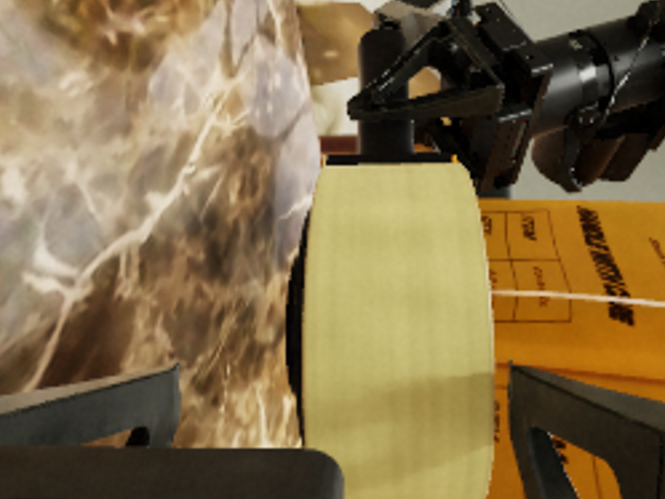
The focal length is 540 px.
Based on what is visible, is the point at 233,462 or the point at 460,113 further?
the point at 460,113

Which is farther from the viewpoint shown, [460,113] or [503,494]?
[503,494]

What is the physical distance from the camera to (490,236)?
4.027 ft

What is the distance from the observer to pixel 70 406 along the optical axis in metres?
0.100

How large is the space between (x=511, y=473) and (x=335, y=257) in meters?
0.769

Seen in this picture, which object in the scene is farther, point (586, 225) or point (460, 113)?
point (586, 225)

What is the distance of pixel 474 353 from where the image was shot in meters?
0.135

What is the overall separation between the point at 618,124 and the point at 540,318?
0.686 m

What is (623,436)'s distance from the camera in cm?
7.8

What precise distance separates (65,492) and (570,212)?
4.432 ft

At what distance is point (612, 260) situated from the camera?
3.505 feet

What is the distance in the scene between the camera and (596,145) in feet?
1.127

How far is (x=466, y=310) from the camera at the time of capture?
13.6 centimetres

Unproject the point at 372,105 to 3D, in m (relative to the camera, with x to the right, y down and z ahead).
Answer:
(0.025, -0.079, 0.272)

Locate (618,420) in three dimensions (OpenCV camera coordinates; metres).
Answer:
(0.043, 0.024, 0.079)

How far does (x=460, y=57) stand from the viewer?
272 millimetres
